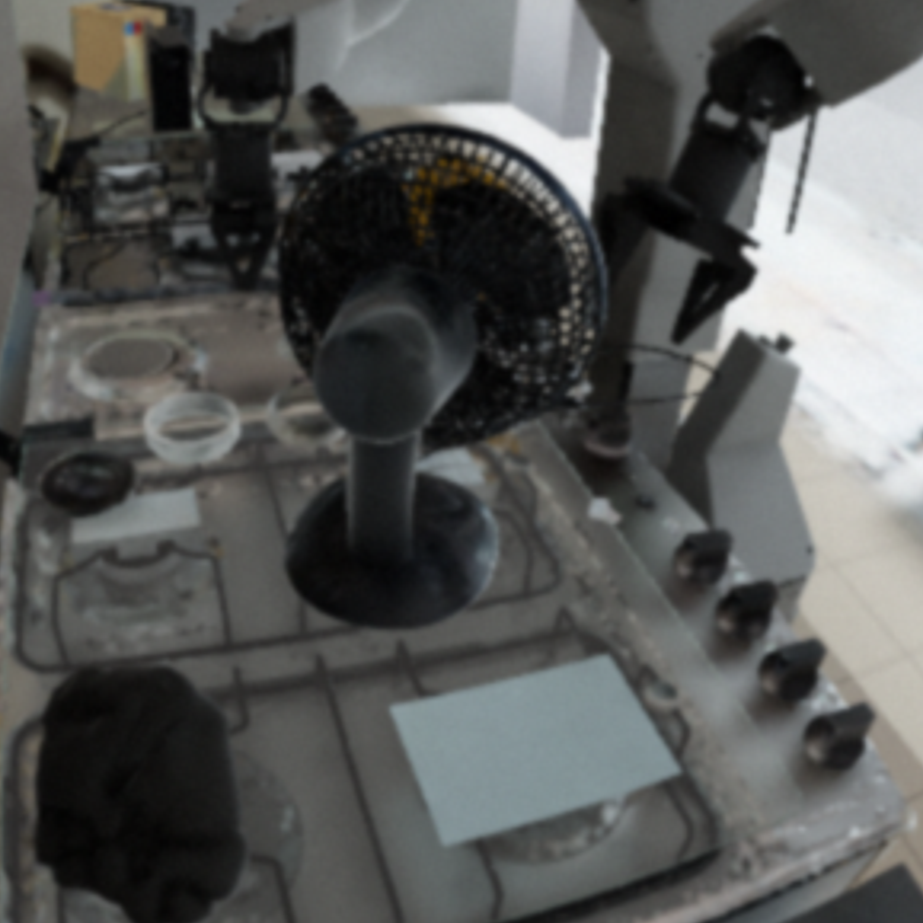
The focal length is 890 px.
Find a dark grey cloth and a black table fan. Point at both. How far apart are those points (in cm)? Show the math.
Dark grey cloth: pixel (145, 825), depth ≈ 35.1 cm
Black table fan: pixel (410, 547), depth ≈ 53.1 cm
Gap in the image plane ≈ 15.4 cm
Depth gap = 53.1 - 35.1 = 18.0 cm
Total distance = √(gap in the image plane² + depth gap²) = √(15.4² + 18.0²) = 23.7 cm
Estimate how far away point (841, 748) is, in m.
0.461
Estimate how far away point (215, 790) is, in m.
0.377
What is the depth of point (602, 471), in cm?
73.4
